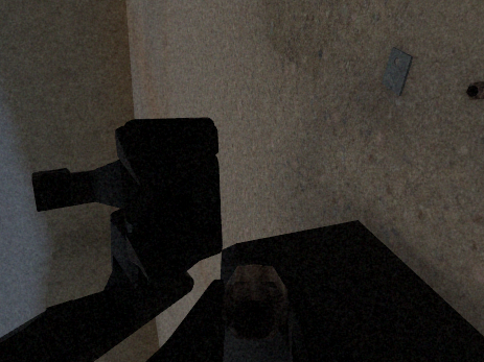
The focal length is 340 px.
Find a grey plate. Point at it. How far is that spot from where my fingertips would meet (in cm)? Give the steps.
Where the fingertips would meet: at (256, 294), depth ≈ 10.7 cm
Grey plate: at (400, 62), depth ≈ 48.2 cm
Ahead = object depth − fingertip depth = 48.2 − 10.7 = 37.5 cm
Right of the fingertips ≈ 20.3 cm
Down from the fingertips ≈ -19.0 cm
Straight-line distance = √(ahead² + right² + down²) = √(37.5² + 20.3² + (-19.0)²) = 46.7 cm
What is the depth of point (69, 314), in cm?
48.1
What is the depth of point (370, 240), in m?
0.499
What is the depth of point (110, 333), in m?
0.487
